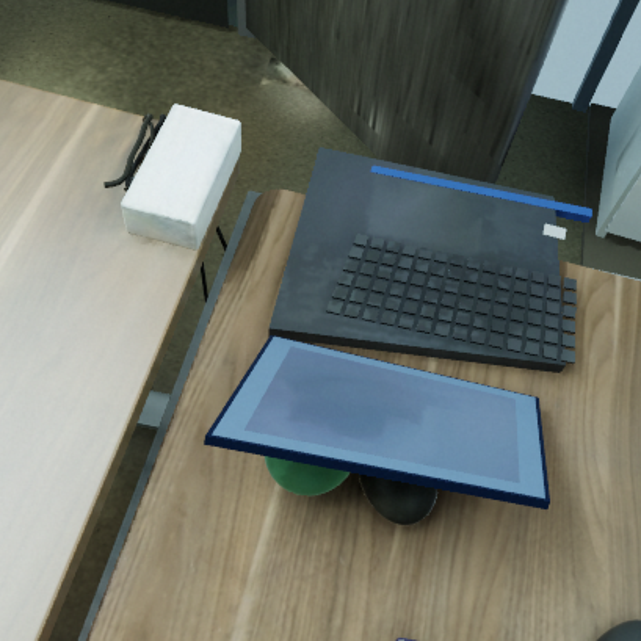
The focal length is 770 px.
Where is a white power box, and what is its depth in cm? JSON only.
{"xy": [154, 202], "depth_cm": 72.5}
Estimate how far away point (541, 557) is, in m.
0.674
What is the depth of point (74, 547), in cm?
59.3
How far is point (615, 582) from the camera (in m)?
0.669
